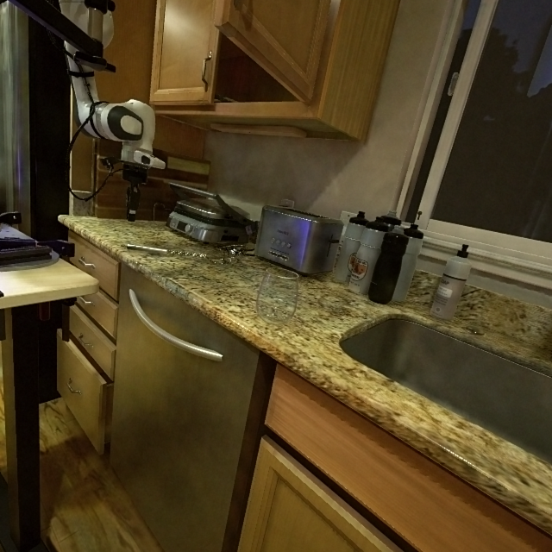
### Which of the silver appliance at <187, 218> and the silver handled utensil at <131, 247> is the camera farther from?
the silver appliance

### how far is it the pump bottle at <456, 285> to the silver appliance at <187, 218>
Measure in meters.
0.982 m

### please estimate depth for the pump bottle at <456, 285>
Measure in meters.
0.865 m

